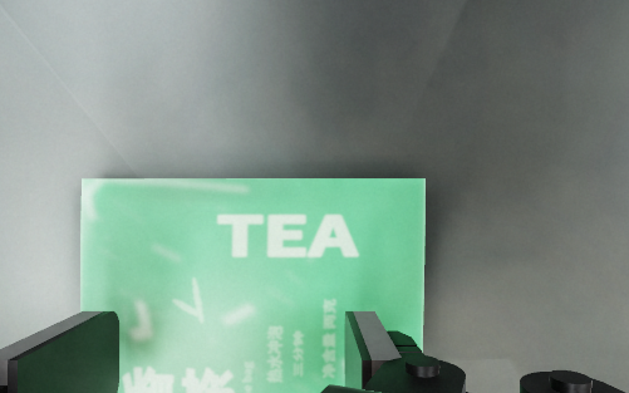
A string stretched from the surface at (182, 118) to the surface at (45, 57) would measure 42 mm.
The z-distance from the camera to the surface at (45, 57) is 130 mm.
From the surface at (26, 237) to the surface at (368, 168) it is 97 mm.
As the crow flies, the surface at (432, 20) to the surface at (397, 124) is 31 mm.
